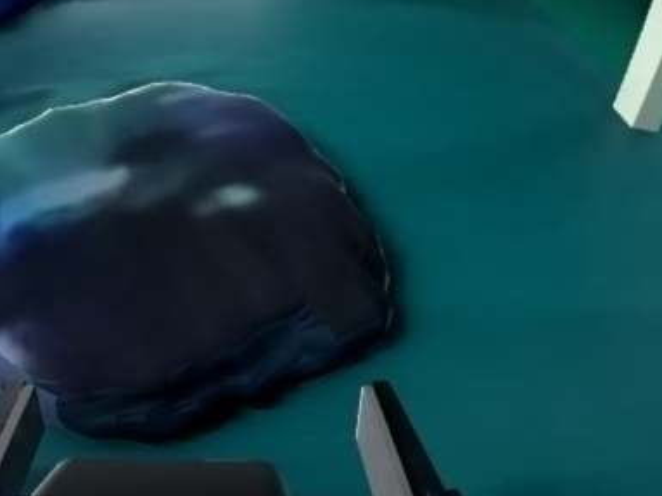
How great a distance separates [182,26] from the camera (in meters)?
0.55

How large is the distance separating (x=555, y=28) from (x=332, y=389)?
0.66 meters

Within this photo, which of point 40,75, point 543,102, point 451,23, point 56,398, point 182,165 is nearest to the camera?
point 56,398

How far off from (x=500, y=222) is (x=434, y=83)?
7.49 inches

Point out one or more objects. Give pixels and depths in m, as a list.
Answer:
- dark cloth bag (208, 223): 0.279 m

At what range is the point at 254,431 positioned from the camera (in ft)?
0.80

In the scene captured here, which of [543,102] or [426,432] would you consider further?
[543,102]

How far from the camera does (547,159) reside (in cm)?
45.1

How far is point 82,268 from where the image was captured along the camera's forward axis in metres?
0.25

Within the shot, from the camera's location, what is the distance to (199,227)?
27.8cm

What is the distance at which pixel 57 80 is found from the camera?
0.45 metres

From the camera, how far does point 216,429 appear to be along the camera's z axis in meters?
0.24

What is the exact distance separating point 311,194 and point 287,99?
6.90 inches

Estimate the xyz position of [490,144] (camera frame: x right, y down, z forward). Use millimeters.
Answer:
(129, -85, 451)

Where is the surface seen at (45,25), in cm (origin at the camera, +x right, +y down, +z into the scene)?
(-29.8, -25.7, 54.9)

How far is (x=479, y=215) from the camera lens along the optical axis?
15.00 inches

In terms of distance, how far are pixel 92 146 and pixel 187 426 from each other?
182mm

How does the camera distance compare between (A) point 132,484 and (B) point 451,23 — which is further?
(B) point 451,23
